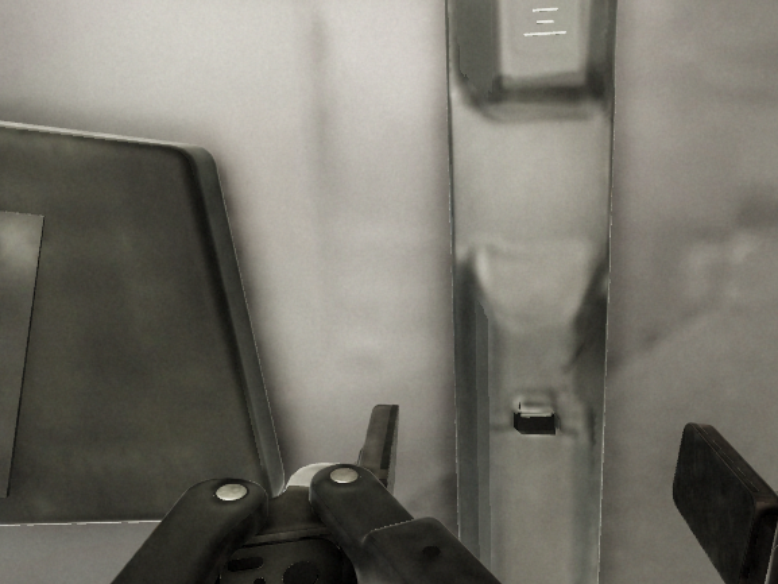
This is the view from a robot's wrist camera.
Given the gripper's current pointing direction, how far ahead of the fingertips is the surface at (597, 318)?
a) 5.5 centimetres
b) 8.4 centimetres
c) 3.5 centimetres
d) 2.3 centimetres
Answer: d) 2.3 centimetres
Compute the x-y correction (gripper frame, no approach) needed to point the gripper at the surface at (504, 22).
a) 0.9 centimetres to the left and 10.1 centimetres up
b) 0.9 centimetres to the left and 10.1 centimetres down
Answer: a) 0.9 centimetres to the left and 10.1 centimetres up
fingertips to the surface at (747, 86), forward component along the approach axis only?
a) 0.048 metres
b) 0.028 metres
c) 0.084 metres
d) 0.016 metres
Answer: a) 0.048 metres
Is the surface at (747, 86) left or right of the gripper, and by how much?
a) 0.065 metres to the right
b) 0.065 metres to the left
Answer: a) 0.065 metres to the right
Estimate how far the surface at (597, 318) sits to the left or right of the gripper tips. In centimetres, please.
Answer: 2.0 centimetres to the right
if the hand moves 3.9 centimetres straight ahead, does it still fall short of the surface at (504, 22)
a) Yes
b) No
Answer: b) No
